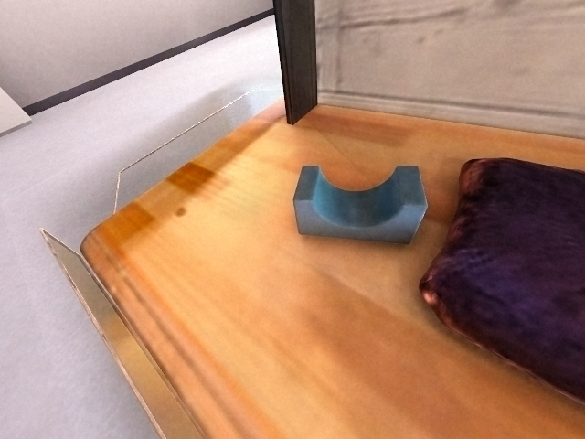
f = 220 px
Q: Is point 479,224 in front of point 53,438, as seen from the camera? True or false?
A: True.
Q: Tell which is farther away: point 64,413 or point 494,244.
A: Between point 64,413 and point 494,244, the greater distance from the camera belongs to point 64,413.
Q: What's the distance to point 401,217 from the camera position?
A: Relative to the camera, point 401,217 sits at a depth of 10.9 cm.
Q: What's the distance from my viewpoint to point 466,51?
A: Point 466,51 has a depth from the camera of 16.4 cm.
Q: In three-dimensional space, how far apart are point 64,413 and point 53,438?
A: From point 64,413 to point 53,438 it is 4.6 cm.
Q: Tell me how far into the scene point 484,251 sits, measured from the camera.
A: From where the picture was taken, point 484,251 is about 9.5 cm away.
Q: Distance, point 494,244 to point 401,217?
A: A straight line from point 494,244 to point 401,217 would be 3.3 cm long.
